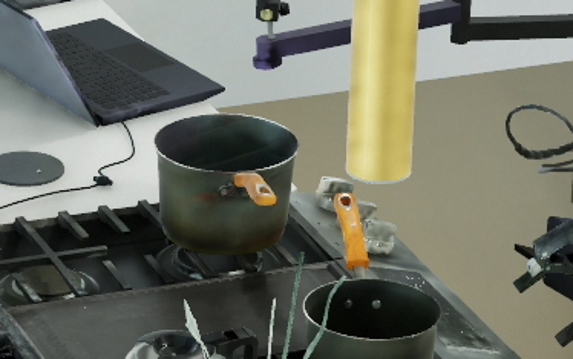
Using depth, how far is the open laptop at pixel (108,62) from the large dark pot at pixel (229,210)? Close to 0.7 m.
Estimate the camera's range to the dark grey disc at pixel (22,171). That's 4.9 m.
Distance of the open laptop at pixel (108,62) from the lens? Its depth is about 5.3 m.
